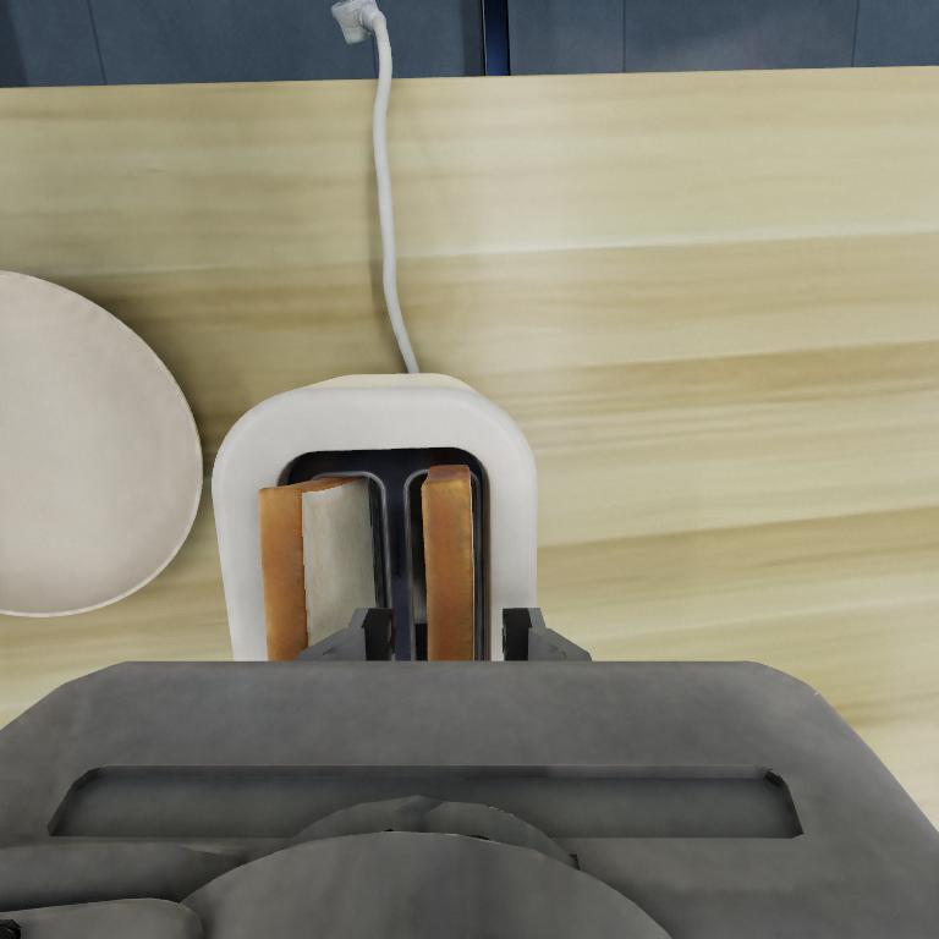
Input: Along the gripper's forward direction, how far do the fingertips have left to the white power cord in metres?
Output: about 0.123 meters
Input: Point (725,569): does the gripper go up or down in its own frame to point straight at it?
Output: down
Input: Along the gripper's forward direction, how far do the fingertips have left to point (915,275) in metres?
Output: about 0.209 meters
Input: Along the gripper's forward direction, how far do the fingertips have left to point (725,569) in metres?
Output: about 0.198 meters
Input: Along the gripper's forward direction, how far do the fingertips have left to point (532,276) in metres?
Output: about 0.180 meters
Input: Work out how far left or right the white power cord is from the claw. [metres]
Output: left: 0.039 meters
